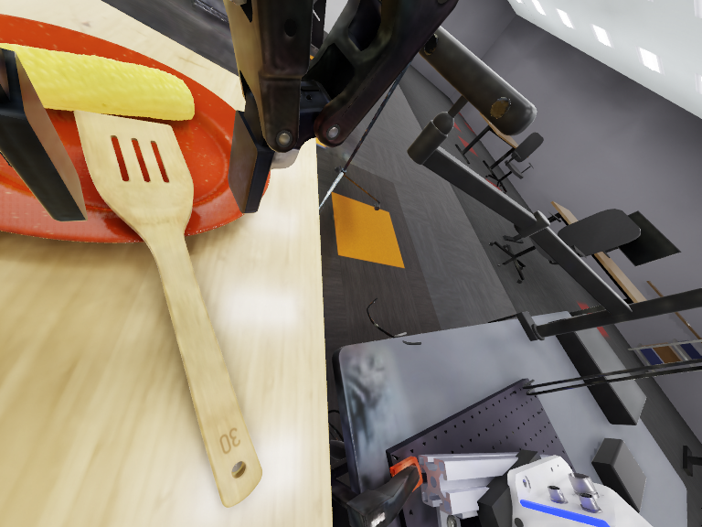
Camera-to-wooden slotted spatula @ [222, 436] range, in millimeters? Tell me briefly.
Roughly 134 mm.

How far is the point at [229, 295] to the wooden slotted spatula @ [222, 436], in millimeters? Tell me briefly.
About 103 mm apart.

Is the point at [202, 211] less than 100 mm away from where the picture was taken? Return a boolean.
false

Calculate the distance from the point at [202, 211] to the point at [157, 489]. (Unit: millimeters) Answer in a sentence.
It comes to 194 mm.

